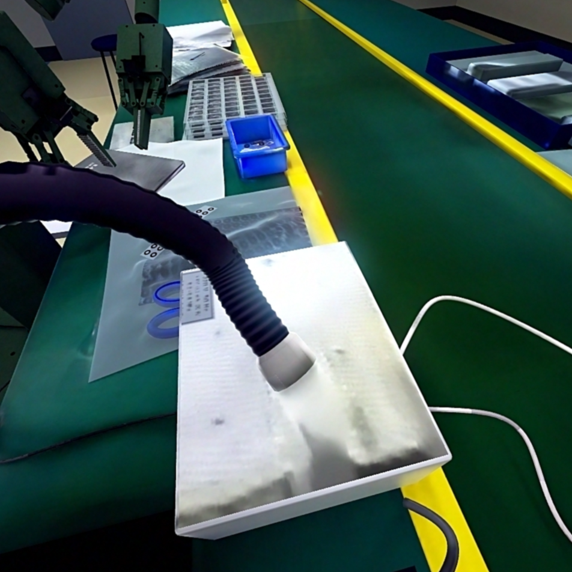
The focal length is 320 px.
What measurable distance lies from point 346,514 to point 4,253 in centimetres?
81.0

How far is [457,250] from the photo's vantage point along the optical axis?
1.438 feet

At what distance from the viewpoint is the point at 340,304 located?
0.897 feet

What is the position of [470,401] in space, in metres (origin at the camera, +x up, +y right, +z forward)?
(-0.114, 0.182, 0.308)

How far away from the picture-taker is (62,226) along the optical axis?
1.087 meters

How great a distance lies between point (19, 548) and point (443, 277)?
0.492 m

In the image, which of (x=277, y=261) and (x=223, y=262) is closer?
(x=223, y=262)

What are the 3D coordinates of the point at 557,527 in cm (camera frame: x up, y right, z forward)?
(-18.8, 21.1, 24.3)

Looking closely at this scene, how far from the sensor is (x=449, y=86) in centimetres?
80.3

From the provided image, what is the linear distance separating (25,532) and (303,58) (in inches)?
50.17

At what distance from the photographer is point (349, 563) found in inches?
9.26

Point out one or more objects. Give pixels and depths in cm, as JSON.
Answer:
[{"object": "black hose", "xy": [117, 209], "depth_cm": 17.1}, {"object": "blue bin", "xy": [274, 134], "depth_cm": 63.4}, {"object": "black cable", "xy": [54, 446], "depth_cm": 29.9}, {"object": "silvery-grey flat package", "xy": [211, 57], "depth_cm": 91.4}]

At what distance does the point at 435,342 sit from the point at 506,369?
0.236 feet

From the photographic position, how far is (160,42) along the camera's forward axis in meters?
0.596

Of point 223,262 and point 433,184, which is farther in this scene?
point 433,184

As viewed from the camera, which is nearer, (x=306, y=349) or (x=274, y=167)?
(x=306, y=349)

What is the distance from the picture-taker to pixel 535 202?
49.6 cm

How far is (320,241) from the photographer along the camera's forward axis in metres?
0.454
